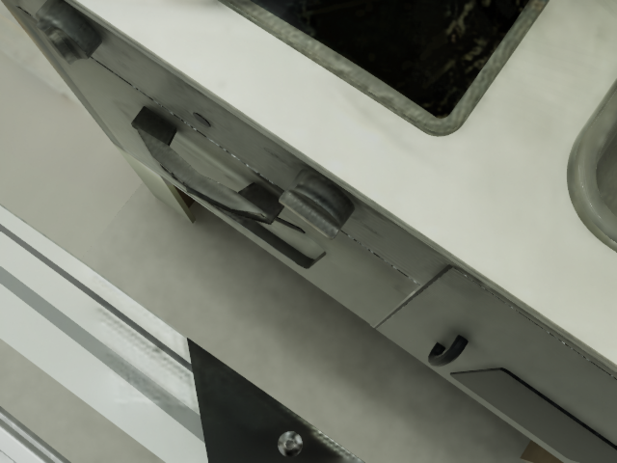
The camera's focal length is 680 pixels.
From the viewpoint of this photo, the oven knob at pixel [332, 206] is 36.9 centimetres away.
Measured from the camera, the oven door at pixel [201, 170] is 57.9 centimetres away.
Of the two, the surface at [147, 166] and the surface at [586, 130], the farther is the surface at [147, 166].
The surface at [13, 414] appears at a camera distance of 96.0 centimetres.
The distance between the camera and the surface at [387, 271] comes out to 46.5 centimetres.
The oven knob at pixel [332, 206] lies at a distance from the oven door at pixel [201, 170] of about 23.7 centimetres.
In this image, the depth of the surface at [508, 355] is roughly 45.6 centimetres.
In camera coordinates, the surface at [480, 54] has a depth of 34.0 centimetres.
